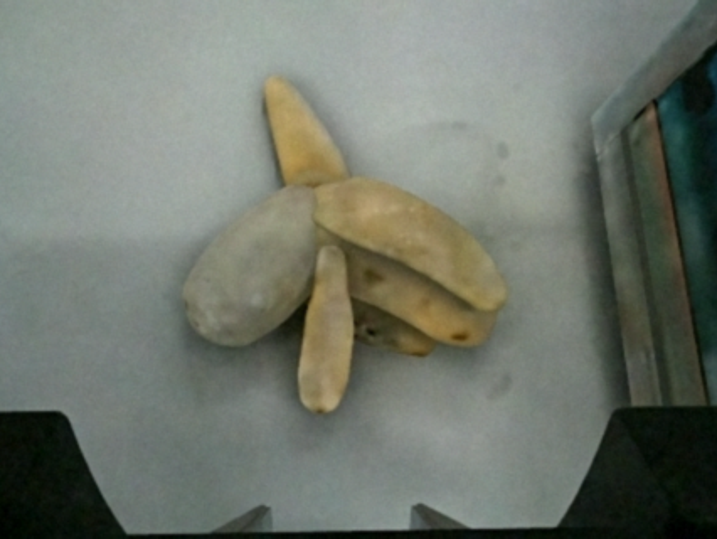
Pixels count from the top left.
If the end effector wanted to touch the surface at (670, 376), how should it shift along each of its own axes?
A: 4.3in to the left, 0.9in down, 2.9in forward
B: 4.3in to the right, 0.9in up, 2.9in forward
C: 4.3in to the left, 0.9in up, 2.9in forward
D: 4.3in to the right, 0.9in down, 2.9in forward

D

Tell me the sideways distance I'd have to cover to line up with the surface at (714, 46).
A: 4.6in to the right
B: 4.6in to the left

A

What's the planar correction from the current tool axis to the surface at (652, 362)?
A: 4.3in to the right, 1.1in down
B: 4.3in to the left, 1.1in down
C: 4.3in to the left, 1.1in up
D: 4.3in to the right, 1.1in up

A

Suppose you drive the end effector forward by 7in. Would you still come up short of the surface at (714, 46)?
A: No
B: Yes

A

